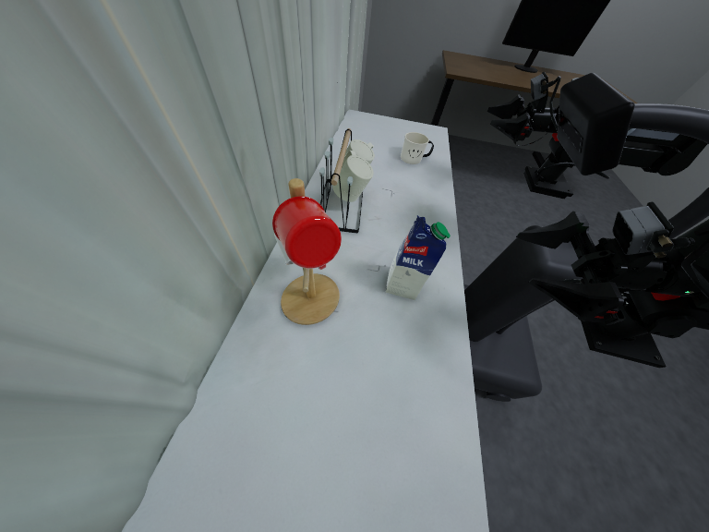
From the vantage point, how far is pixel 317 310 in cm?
51.0

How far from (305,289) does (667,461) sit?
73.72 inches

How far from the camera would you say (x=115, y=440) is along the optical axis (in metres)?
0.283

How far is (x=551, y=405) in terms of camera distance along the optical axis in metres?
1.133

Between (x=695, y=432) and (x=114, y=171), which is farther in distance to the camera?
(x=695, y=432)

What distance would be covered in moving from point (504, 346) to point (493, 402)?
0.320m

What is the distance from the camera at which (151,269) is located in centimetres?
27.9

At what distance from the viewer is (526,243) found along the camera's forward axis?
0.669 meters

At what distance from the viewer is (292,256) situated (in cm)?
25.3

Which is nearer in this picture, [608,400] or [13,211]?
[13,211]

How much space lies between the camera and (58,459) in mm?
228

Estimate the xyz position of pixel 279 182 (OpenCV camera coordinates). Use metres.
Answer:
(-0.192, -0.213, 0.579)

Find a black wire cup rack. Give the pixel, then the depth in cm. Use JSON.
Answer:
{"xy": [327, 154], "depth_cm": 59.8}

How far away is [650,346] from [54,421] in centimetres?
85.1

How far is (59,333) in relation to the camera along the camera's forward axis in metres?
0.201

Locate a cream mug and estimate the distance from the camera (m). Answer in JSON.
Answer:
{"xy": [358, 144], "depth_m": 0.662}

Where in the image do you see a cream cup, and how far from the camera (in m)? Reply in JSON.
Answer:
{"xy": [410, 149], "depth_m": 0.872}

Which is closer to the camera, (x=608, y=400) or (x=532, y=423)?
(x=532, y=423)

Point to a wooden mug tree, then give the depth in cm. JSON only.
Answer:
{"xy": [308, 294], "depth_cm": 50.7}

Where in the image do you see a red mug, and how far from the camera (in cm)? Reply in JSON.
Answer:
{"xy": [306, 243], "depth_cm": 25.4}

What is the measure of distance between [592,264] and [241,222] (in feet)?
1.892

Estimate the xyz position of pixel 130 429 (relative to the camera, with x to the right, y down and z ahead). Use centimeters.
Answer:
(-29.0, 21.1, 29.4)
